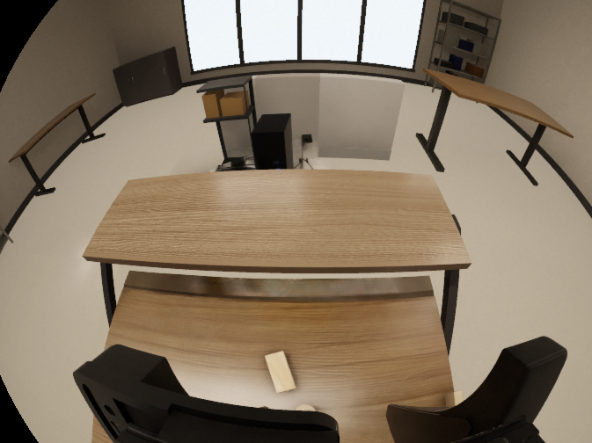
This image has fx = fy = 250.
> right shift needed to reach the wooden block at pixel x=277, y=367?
No.
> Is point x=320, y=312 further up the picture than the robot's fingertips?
Yes.
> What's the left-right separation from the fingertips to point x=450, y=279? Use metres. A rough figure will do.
Right 0.21 metres.
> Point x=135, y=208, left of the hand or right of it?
Left.
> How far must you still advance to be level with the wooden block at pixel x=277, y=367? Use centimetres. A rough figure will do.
18 centimetres.
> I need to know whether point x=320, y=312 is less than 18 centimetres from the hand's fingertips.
No.
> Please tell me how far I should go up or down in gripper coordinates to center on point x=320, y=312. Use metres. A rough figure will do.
Down 0.05 metres.
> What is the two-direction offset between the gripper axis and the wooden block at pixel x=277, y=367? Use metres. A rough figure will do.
Left 0.07 metres, down 0.11 metres.
